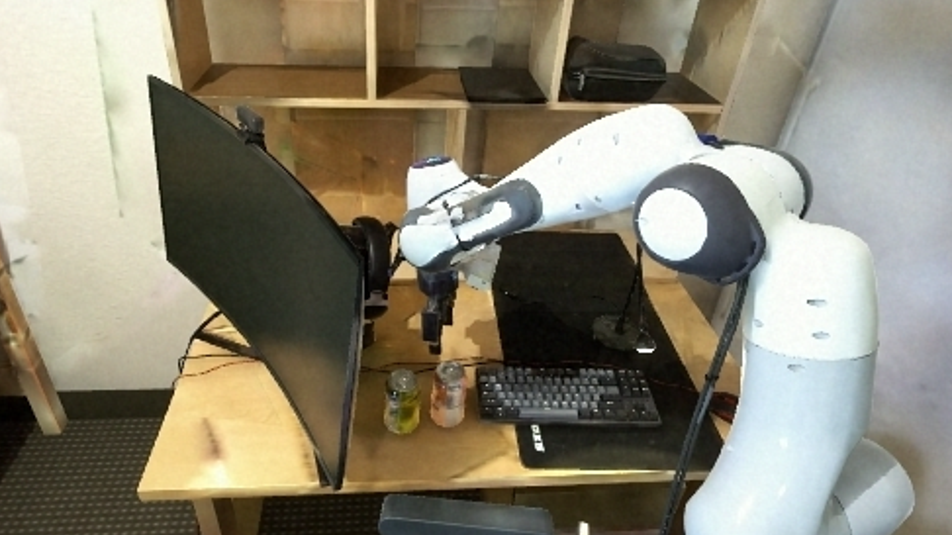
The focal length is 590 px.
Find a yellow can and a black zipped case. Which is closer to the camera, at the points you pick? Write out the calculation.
Yellow can: pixel (408, 410), depth ≈ 110.4 cm
Black zipped case: pixel (629, 71), depth ≈ 125.6 cm
Compare the depths: 110.4 < 125.6
Closer to the camera: yellow can
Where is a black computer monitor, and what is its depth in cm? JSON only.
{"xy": [265, 238], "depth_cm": 96.9}
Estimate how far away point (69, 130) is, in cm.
154.9
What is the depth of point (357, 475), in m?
1.059
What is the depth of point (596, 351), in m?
1.347
